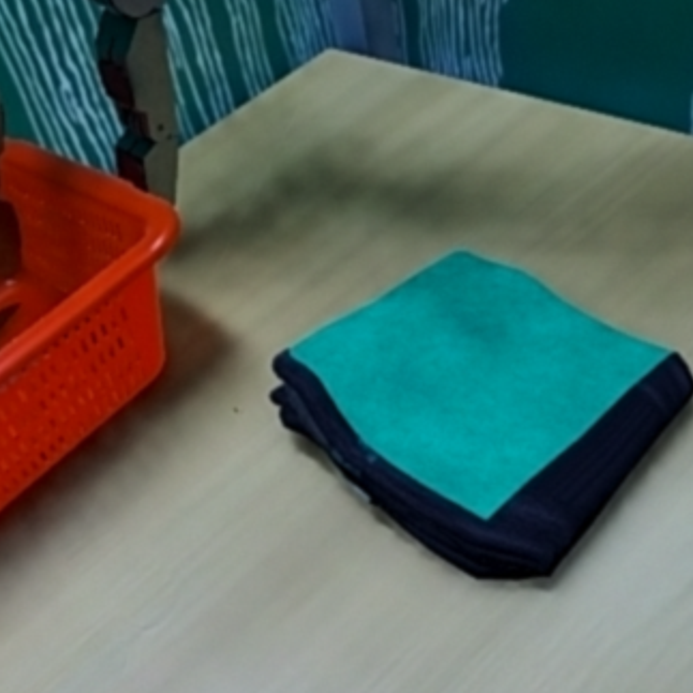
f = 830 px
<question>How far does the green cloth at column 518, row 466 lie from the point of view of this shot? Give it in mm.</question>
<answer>Around 374 mm.</answer>
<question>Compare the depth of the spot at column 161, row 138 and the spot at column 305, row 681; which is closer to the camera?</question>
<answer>The spot at column 305, row 681 is in front.</answer>
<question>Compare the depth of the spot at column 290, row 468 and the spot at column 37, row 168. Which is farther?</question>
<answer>The more distant is the spot at column 37, row 168.</answer>
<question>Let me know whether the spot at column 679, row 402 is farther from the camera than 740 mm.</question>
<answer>no</answer>
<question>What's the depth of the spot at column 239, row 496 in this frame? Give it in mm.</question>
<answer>It's roughly 425 mm from the lens.</answer>
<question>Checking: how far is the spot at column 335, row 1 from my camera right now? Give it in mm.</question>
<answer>I'd estimate 788 mm.</answer>
